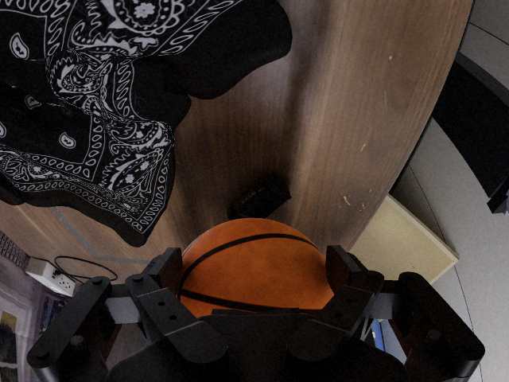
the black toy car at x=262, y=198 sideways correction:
right 0.010 m
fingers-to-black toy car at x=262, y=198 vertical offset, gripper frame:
up 0.015 m
